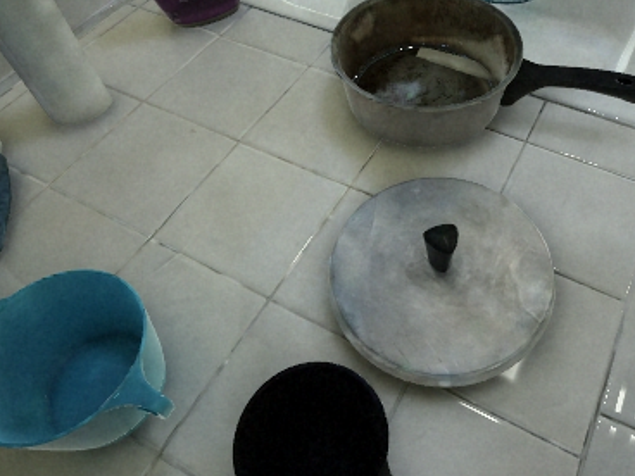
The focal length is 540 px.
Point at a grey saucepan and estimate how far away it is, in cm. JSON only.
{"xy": [446, 102], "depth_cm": 49.7}
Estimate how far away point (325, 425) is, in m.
0.33
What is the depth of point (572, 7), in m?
0.84
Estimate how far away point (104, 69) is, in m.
0.53
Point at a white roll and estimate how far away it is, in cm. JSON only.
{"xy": [49, 57], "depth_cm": 43.3}
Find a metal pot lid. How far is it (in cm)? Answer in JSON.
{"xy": [470, 276], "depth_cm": 36.0}
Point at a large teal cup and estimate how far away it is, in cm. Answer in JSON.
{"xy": [71, 368], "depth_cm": 34.8}
